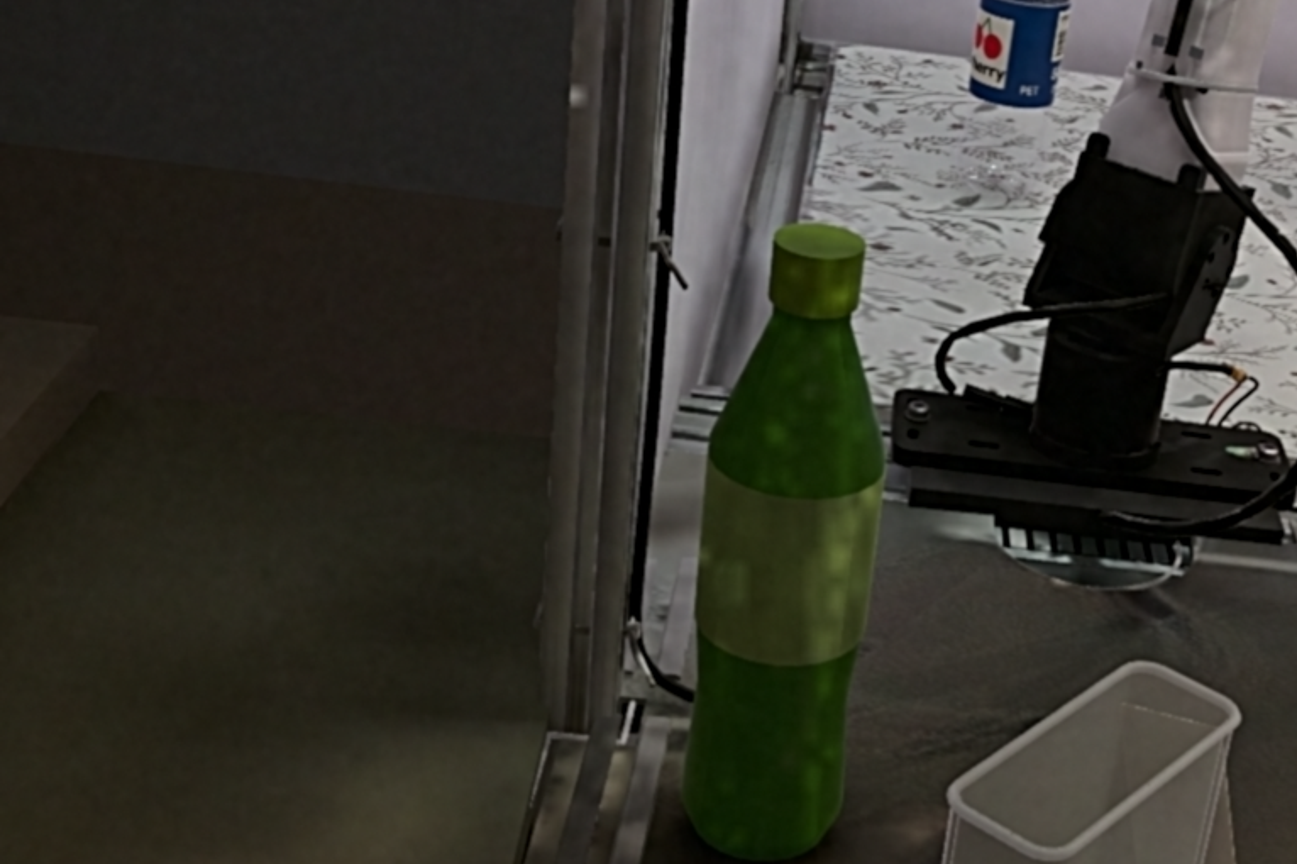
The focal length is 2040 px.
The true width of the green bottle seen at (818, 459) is 0.059 m.
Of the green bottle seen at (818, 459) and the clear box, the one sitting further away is the green bottle.
